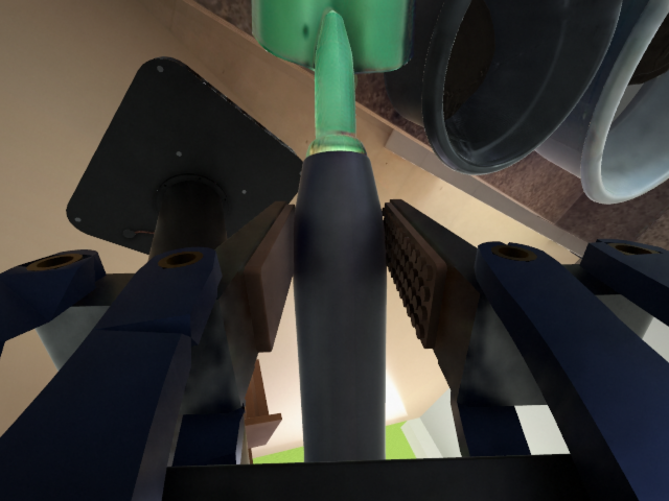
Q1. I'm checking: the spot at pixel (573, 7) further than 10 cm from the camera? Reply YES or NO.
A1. YES

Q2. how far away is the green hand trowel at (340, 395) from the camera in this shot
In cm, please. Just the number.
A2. 8.5

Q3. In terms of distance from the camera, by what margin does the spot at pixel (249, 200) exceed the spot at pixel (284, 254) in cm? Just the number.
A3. 79.9

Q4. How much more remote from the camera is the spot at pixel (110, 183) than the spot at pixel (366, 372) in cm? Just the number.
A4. 62.5

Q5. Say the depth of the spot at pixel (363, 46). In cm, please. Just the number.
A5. 9.7

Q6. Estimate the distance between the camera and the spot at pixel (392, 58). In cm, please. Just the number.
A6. 9.7

